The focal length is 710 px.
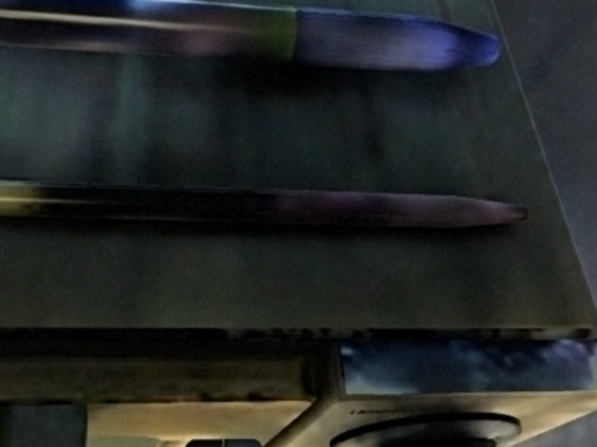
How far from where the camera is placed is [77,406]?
130mm

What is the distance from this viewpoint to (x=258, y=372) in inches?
5.55

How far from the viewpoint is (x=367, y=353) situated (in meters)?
0.15

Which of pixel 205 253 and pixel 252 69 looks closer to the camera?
pixel 205 253

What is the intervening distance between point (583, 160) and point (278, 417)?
204mm

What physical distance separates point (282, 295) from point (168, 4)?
0.07m

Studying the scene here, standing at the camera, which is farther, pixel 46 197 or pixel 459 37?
pixel 459 37

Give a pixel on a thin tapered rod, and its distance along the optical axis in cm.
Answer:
(253, 205), 14.6 cm

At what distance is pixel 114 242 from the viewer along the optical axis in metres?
0.14

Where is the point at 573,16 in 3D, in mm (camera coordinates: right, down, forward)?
(120, -91, 318)

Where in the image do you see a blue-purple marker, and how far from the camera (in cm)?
(172, 20), 15.7 cm

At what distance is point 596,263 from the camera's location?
0.29 m

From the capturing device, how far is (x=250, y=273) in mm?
146

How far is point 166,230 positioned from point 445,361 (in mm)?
63

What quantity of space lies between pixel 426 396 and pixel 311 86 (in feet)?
0.25

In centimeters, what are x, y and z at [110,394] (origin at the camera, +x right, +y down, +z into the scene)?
(-3.5, 3.2, 13.1)

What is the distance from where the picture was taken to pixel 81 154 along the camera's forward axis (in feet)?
0.49

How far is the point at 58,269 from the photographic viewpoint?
0.445ft
